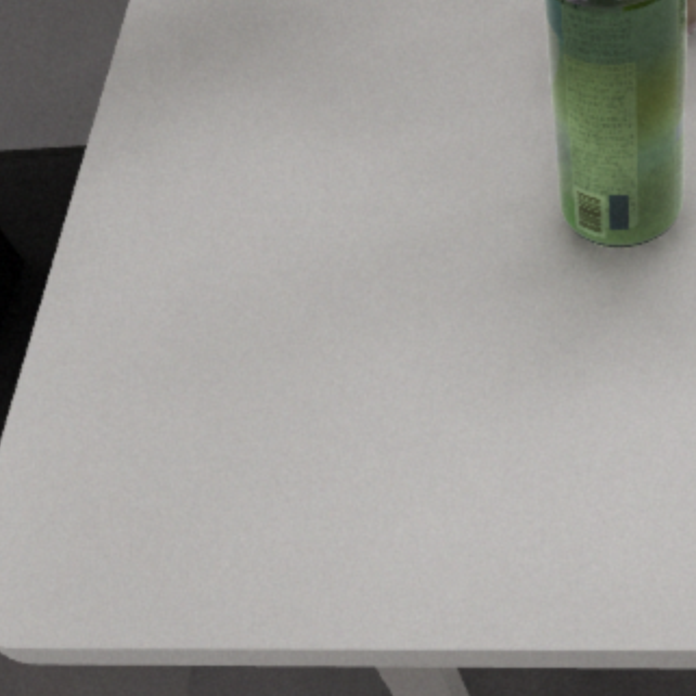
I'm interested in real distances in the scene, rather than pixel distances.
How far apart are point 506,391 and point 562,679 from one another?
79.3 centimetres

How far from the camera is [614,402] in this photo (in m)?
0.462

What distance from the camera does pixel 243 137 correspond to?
0.600 meters

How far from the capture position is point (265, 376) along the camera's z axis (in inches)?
20.03

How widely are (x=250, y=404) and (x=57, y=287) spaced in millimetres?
140

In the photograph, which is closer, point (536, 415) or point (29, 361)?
point (536, 415)

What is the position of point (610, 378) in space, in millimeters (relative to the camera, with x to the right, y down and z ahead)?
(113, 12, 469)

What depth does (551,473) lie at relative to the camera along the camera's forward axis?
0.451m

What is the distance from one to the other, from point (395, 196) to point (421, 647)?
0.231m

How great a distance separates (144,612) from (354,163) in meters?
0.253

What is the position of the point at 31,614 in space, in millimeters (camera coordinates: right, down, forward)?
(-135, 112, 468)

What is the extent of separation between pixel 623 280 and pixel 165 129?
0.919 feet

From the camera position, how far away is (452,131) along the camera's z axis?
56.8 centimetres

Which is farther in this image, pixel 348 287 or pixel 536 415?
pixel 348 287

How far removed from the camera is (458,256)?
0.522 meters

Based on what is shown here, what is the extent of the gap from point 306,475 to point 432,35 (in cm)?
28.1

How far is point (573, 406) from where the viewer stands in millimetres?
466

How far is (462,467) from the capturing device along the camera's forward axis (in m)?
0.461

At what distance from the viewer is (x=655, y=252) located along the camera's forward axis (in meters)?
0.499

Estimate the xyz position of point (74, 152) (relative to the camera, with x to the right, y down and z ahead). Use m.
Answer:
(-0.382, -0.274, 1.489)
